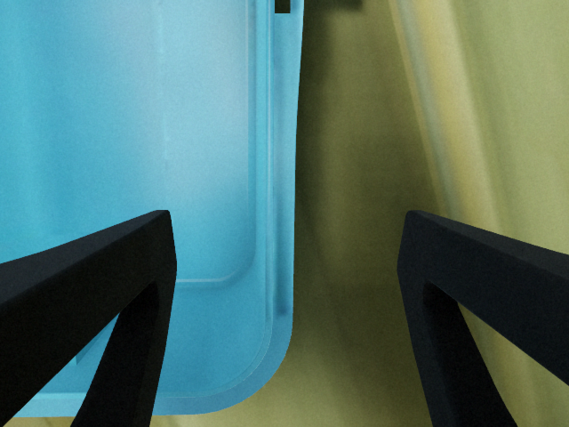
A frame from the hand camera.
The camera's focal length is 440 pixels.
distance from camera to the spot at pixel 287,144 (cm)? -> 9.6 centimeters
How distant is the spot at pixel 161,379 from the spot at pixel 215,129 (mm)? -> 86 millimeters
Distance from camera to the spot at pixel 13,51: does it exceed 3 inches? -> yes
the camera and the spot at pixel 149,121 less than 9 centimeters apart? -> no
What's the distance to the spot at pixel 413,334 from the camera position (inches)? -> 3.2 inches
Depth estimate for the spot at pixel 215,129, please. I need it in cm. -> 15.8 centimeters
